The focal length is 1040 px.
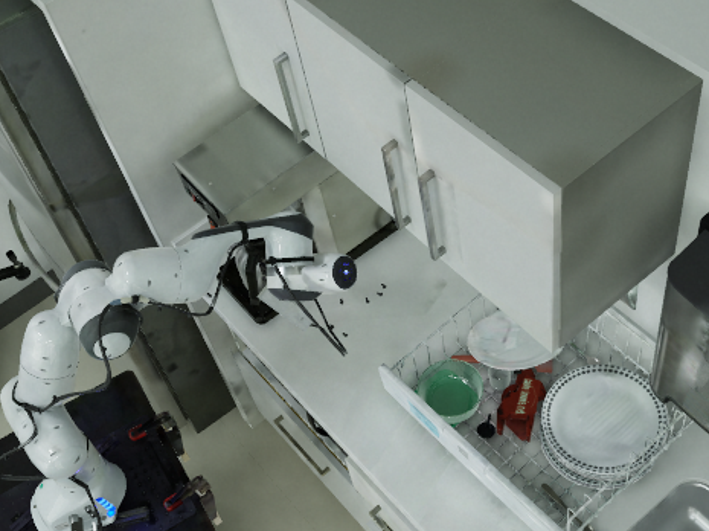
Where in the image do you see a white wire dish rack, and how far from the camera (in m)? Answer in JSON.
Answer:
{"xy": [461, 444], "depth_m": 2.201}

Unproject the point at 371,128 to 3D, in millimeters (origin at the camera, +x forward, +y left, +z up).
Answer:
(1966, -32, 256)

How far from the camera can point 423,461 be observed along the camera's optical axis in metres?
2.336

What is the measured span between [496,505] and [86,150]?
1227 millimetres

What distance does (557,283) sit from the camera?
1744 mm

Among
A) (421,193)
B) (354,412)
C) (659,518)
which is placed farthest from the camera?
(354,412)

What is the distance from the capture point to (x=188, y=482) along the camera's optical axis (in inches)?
93.79

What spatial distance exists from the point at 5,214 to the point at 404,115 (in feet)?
7.006

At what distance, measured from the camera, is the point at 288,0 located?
6.289ft

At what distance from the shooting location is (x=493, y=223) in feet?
5.838

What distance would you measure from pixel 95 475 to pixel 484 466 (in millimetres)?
842

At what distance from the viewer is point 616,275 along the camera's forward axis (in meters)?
1.880

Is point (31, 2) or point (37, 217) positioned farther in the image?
point (37, 217)

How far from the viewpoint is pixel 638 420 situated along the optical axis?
7.390 ft

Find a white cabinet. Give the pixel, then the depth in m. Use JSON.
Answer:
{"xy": [496, 228], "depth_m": 1.781}

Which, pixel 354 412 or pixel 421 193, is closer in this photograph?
pixel 421 193

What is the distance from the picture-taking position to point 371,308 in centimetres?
260.0

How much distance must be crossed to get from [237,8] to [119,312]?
27.13 inches

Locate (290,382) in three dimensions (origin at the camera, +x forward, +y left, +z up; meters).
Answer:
(2.510, 0.154, -0.281)
